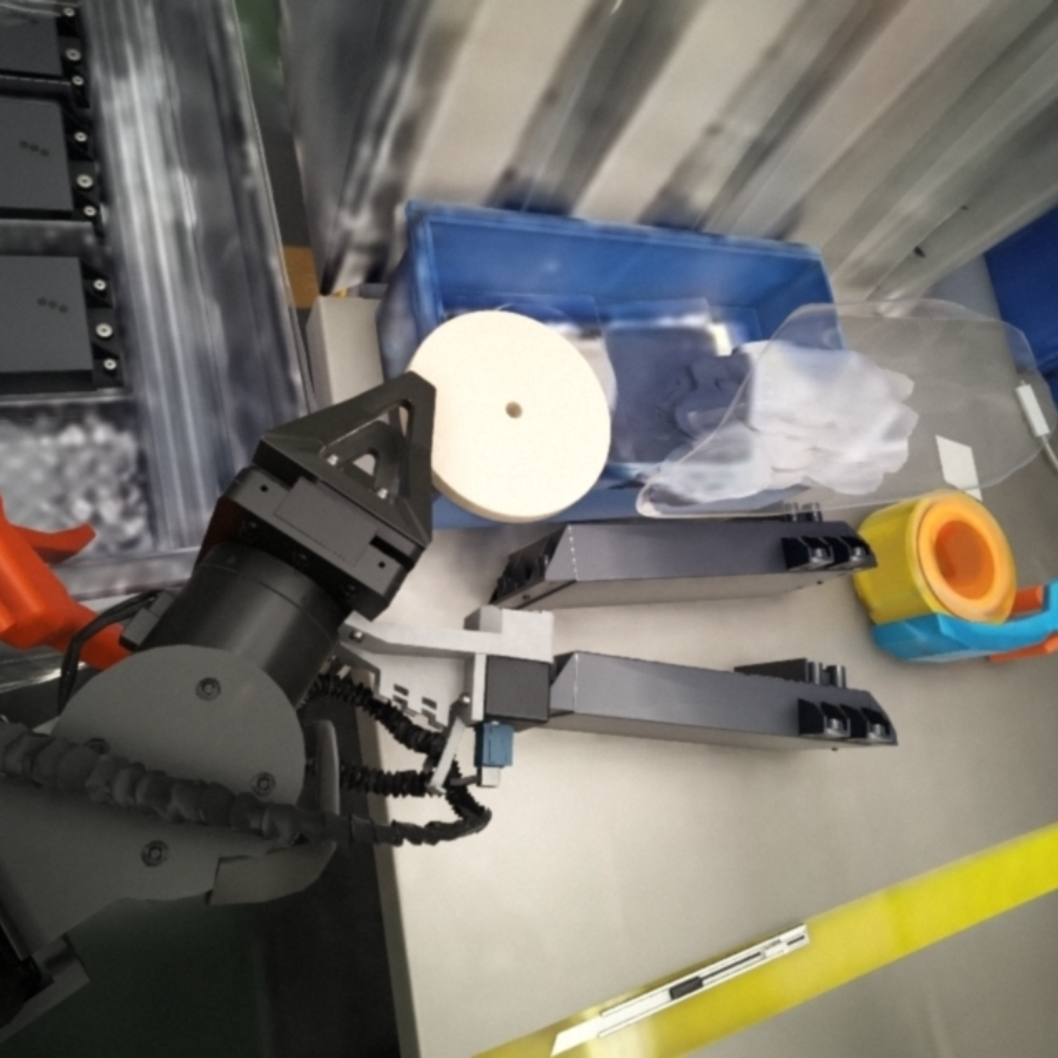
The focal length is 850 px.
Measured from the camera, the closer of the clear plastic bag seen at 978,383 and the cream polishing disc is the cream polishing disc.
The object referred to as the clear plastic bag seen at 978,383 is roughly twenty-one centimetres long.
